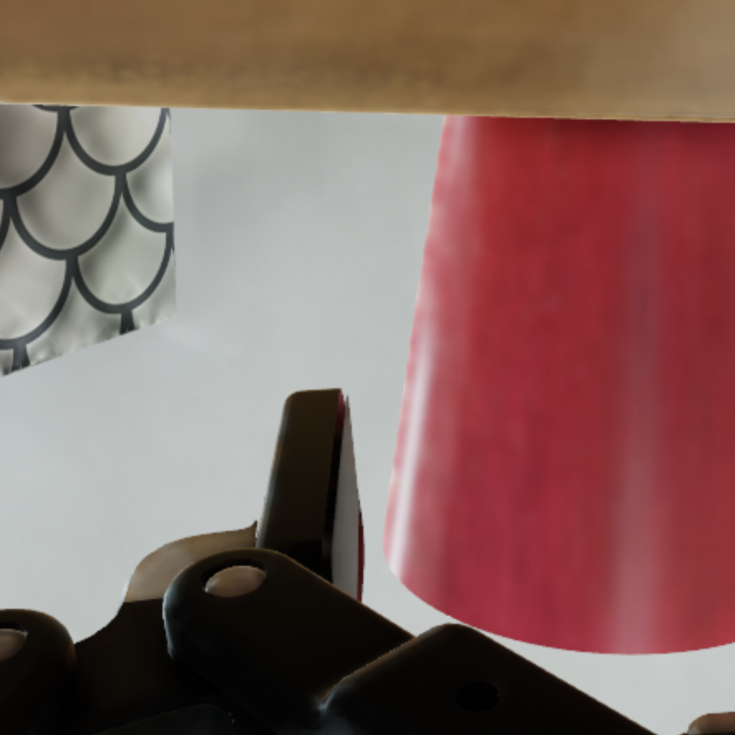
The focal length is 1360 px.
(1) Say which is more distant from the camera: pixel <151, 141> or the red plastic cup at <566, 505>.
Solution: Pixel <151, 141>.
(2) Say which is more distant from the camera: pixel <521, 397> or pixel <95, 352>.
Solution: Pixel <95, 352>.
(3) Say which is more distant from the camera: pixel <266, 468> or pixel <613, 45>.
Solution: Pixel <266, 468>.
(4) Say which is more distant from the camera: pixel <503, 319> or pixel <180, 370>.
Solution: Pixel <180, 370>.
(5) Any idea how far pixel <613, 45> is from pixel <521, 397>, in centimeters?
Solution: ~5.5 cm.
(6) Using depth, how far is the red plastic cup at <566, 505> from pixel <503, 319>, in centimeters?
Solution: ~2.9 cm.
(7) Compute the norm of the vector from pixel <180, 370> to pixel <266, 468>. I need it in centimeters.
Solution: ~7.0 cm.
